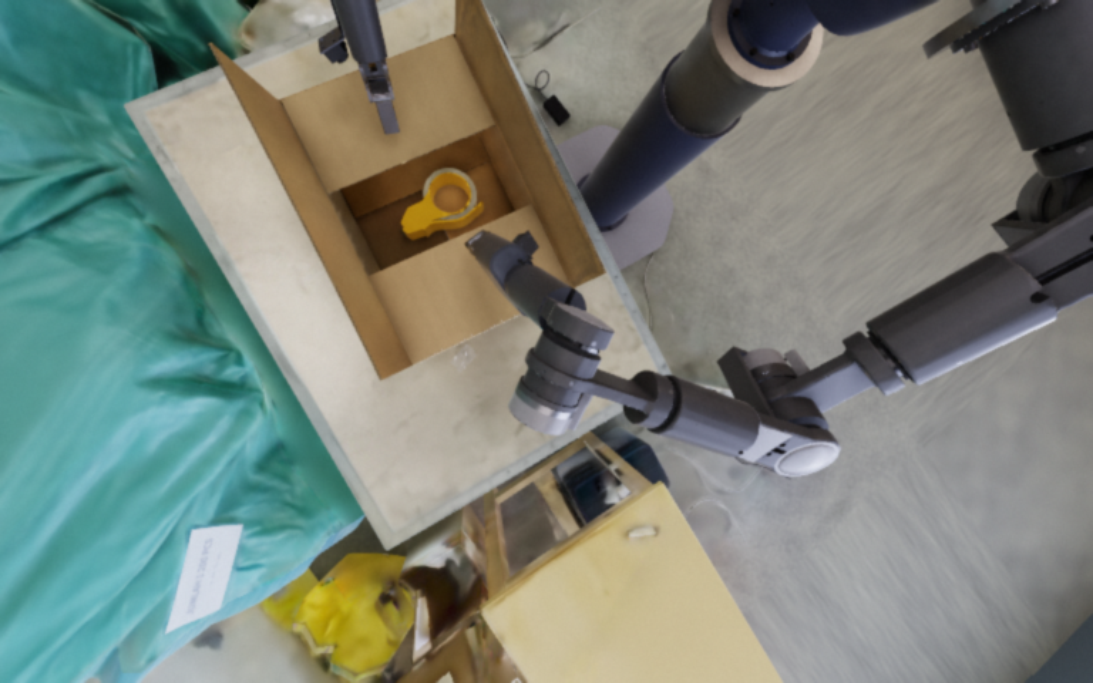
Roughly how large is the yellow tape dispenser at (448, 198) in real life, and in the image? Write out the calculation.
True span ≈ 14.9 cm
Edges: (401, 222), (475, 186)
Span in the image = √((475 - 401)² + (222 - 186)²) = 82 px
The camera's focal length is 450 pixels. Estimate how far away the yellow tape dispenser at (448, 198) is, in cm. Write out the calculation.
Distance from the camera = focal length · true span / span in the image = 450 · 14.9 / 82 = 81.8 cm
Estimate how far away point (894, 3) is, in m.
0.463
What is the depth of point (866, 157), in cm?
183.4
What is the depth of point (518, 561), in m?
1.644
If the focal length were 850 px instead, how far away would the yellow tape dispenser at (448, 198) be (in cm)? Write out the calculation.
Distance from the camera = focal length · true span / span in the image = 850 · 14.9 / 82 = 154.5 cm
